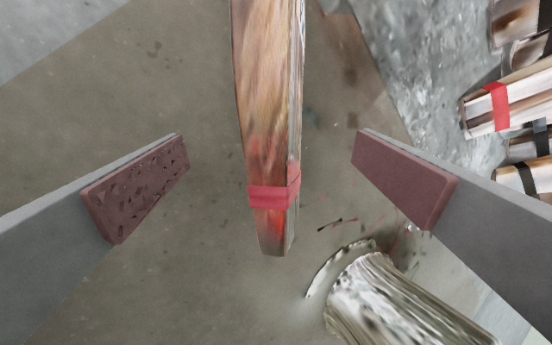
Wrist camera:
Going 10 cm along the direction the fingers point: short of the cricket bat near (259, 38) still? (Y/N)
Answer:
N
How far to go forward till I'm level with point (349, 323) in cm? Answer in a sentence.
Answer:
The remaining forward travel before the fingers are even with point (349, 323) is 5.1 cm.
do i go right to grab point (403, 319)? (Y/N)
Answer:
Y
does the gripper's pointing line pass within 3 cm of the cricket bat near (259, 38)
(Y/N)
Answer:
N
how far left right up down to get on point (349, 323)
(Unit: cm) Answer in a sentence.
Answer:
The planar move that aligns the end effector with point (349, 323) is 13.5 cm right and 34.5 cm down.
whats the distance to point (419, 297) from the gripper fingers
(Unit: cm) Answer in a sentence.
Answer:
From the end effector fingertips to point (419, 297) it is 36.9 cm.
Could you estimate how far point (403, 319) is from the camera in cm? Answer in a sentence.
Answer:
From the viewpoint of this photo, point (403, 319) is 25.9 cm away.
What vertical correction in the tool frame aligns the tool tip with point (403, 319) in cm? Answer in a sentence.
Answer:
In the gripper's frame, point (403, 319) sits relative to its pointing line, up or down, at 28.1 cm down.
